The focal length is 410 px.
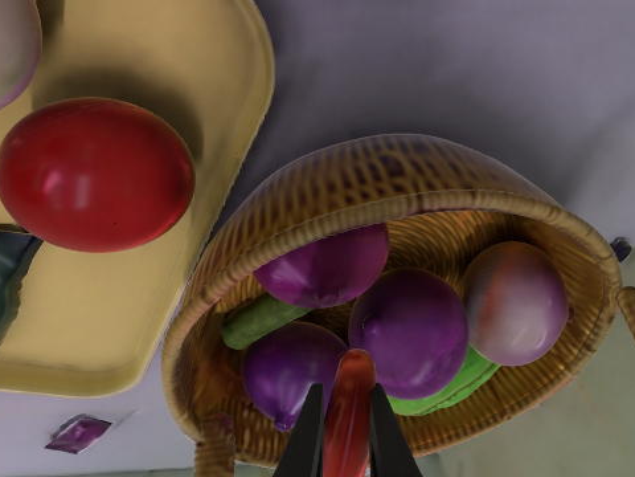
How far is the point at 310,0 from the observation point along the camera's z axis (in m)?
0.18

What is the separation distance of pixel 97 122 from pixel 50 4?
2.13 inches

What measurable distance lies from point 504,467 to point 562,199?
1.052 feet

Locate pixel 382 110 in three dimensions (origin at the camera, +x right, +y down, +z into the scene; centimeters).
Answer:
(3.5, -6.8, 21.3)

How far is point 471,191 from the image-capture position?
0.15 meters

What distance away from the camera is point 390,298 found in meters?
0.23

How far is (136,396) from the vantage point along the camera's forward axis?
14.33 inches

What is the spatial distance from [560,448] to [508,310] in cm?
24.4

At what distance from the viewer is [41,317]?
281mm

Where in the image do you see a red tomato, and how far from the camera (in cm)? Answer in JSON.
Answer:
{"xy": [78, 171], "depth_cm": 15.5}

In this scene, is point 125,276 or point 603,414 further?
point 603,414

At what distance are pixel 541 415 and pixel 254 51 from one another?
0.41m

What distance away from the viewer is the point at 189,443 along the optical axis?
43.6 centimetres

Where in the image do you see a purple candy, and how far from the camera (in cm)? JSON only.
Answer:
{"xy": [70, 441], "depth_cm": 38.1}

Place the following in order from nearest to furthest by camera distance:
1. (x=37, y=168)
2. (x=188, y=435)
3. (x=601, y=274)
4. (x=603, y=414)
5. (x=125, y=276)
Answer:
1. (x=37, y=168)
2. (x=601, y=274)
3. (x=188, y=435)
4. (x=125, y=276)
5. (x=603, y=414)

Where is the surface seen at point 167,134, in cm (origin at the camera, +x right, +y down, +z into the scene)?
(-6.2, -4.4, 17.5)

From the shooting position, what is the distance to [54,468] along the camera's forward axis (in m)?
0.43

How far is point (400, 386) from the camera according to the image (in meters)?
0.23

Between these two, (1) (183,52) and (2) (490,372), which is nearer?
(1) (183,52)
